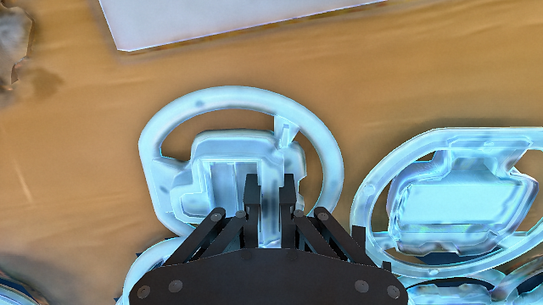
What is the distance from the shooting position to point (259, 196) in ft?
0.488

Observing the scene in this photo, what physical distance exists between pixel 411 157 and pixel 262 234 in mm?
82

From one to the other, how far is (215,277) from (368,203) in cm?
8.6

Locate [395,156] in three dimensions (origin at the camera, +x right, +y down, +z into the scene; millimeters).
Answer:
(55, 2, 148)

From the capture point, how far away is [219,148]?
0.482ft

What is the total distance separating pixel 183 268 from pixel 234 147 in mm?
55

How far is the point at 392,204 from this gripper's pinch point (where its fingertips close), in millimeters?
64

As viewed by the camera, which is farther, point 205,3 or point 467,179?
point 467,179

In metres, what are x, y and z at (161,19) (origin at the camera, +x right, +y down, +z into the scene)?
(-0.040, -0.049, 0.124)

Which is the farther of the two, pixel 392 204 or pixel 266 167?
pixel 392 204

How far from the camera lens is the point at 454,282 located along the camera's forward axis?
0.721 feet

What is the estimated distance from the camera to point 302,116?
5.86 inches

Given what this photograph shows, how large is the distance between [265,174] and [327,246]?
0.136 feet

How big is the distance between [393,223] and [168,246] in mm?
122

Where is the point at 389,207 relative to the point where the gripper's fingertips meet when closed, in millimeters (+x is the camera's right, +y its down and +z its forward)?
(63, 12, 10)

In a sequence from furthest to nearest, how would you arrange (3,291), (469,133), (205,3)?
1. (3,291)
2. (469,133)
3. (205,3)

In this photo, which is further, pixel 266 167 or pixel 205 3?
pixel 266 167

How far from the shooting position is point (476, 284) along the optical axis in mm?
220

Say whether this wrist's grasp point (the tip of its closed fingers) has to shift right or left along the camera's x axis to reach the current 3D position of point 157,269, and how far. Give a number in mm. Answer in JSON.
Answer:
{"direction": "left", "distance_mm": 38}

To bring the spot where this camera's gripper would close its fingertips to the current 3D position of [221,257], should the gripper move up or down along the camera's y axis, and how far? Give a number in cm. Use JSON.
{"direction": "down", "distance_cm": 2.0}

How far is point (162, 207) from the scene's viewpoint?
0.586ft

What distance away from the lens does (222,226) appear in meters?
0.141

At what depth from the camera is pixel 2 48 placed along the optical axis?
130 mm

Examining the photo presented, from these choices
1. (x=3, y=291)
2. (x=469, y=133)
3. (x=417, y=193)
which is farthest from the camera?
(x=3, y=291)

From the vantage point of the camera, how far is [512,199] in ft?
0.538

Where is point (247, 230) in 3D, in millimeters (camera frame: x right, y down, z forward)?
(-10, 32, 137)

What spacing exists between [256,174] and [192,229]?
5.9 centimetres
